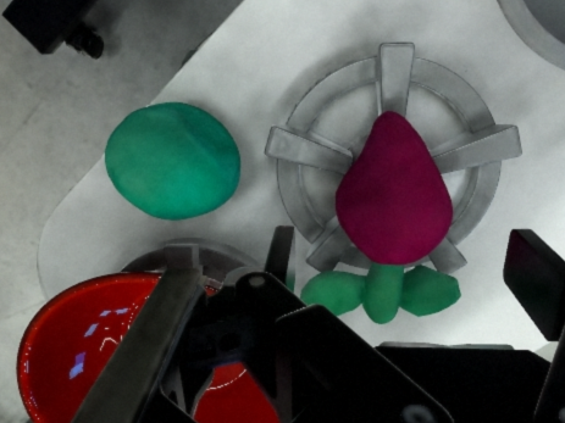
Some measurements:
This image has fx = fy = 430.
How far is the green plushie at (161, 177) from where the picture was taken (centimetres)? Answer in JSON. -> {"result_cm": 21.5}
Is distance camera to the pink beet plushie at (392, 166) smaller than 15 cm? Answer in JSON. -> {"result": false}
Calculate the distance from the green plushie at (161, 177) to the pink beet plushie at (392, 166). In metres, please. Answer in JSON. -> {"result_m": 0.112}
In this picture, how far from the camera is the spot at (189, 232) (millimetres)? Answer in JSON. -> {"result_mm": 288}
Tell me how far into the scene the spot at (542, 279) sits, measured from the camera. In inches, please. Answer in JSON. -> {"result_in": 5.0}
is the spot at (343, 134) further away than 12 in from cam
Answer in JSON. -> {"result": false}
